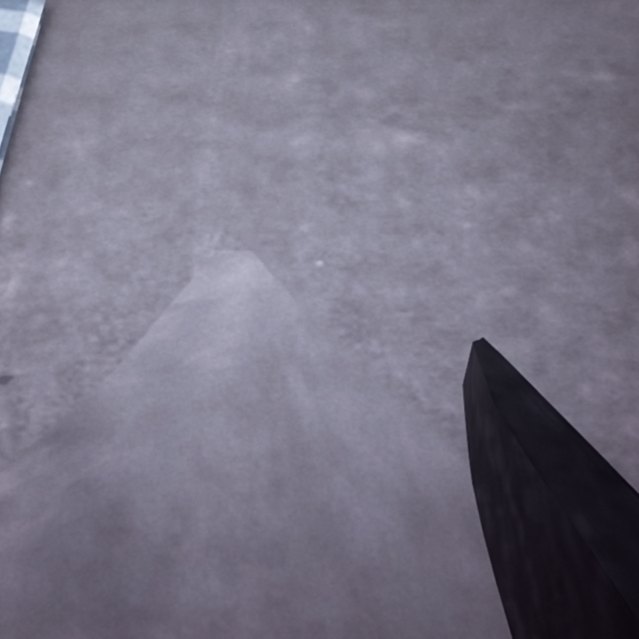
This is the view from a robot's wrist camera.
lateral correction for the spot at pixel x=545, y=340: right
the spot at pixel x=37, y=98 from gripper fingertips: 9.5 inches
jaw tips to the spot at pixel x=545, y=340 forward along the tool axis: 4.5 inches
